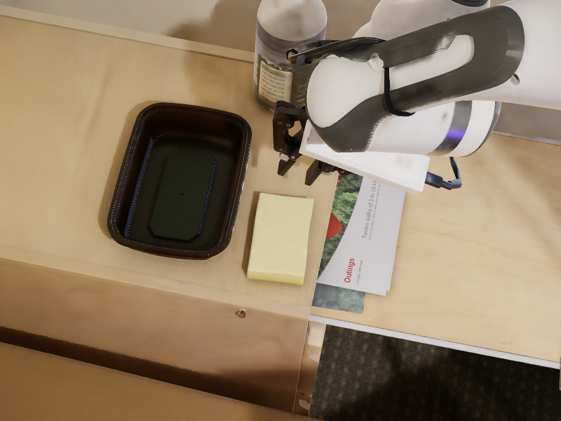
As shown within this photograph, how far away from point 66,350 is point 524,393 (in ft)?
3.151

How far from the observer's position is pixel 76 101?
1428mm

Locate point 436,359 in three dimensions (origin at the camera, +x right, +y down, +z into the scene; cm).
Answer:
(29.6, 28.3, 207.1)

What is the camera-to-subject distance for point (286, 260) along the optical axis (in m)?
1.280

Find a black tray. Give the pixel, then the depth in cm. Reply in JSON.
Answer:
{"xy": [182, 163], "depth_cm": 137.6}

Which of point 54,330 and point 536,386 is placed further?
point 536,386

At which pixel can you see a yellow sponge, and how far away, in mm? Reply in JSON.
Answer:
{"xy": [287, 214], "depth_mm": 1317}

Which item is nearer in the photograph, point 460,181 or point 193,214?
point 460,181

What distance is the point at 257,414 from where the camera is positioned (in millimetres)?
1231

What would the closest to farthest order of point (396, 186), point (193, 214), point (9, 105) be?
1. point (396, 186)
2. point (193, 214)
3. point (9, 105)

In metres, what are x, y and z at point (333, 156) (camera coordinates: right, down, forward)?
(0.053, -0.053, 1.080)

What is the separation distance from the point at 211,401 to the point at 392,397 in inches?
33.15

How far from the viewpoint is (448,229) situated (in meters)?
1.390

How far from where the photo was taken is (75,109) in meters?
1.420

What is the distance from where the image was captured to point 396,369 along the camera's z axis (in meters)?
2.054

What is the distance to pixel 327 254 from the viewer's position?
1350 millimetres

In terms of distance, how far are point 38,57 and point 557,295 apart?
745 mm

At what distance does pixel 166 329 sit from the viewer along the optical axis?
4.423 ft

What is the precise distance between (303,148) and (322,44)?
15.1cm
